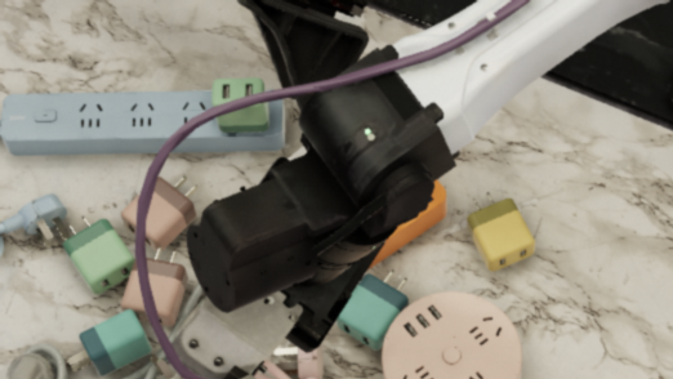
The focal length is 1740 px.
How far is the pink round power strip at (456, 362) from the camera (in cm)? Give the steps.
Real size ≈ 10.8 cm
Edge pixels: (381, 362), (522, 362)
Apparent size = 522 - 381 = 141 px
Depth = focal length · real size / apparent size = 1740 · 10.8 / 141 = 133.3 cm
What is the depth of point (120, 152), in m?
1.441
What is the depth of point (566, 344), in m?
1.383
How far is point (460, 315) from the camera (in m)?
1.359
